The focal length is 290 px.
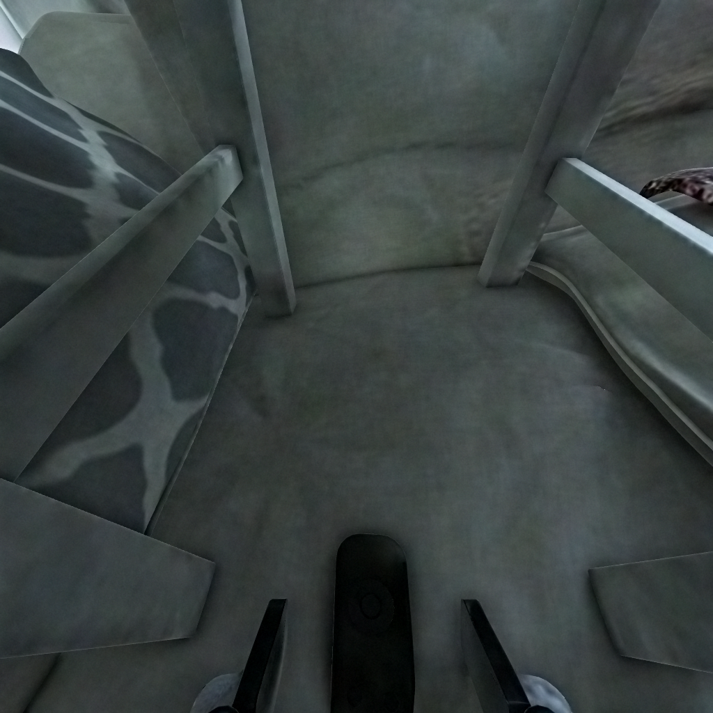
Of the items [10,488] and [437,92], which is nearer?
[10,488]

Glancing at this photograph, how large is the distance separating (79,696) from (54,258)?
19.2cm

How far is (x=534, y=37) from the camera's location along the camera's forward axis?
22.0 cm

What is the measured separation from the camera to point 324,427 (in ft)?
0.663

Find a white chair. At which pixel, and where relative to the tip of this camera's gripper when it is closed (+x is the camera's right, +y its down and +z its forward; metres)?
(114, 596), offset (-0.085, -0.029, -0.032)

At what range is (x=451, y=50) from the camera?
22.8cm

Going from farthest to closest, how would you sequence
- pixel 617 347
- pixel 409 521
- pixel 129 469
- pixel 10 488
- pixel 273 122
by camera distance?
pixel 273 122 > pixel 617 347 > pixel 409 521 > pixel 129 469 > pixel 10 488

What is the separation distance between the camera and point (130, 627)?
10.1 centimetres

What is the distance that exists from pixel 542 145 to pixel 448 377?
17.3 centimetres

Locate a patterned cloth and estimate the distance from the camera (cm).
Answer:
(691, 184), 19.3 cm

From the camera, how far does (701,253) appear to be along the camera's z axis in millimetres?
113

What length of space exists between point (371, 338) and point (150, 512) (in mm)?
179

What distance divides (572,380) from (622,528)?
86mm

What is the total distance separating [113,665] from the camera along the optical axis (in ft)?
0.432

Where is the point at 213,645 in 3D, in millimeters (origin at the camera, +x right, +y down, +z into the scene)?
(-68, 137, 138)

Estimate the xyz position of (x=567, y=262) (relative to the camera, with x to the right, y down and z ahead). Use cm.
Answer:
(17.0, -7.6, 23.5)

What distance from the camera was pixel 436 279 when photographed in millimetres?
326

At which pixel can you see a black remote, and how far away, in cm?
(377,560), 14.0 cm

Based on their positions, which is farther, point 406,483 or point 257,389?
point 257,389

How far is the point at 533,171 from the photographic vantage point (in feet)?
0.694
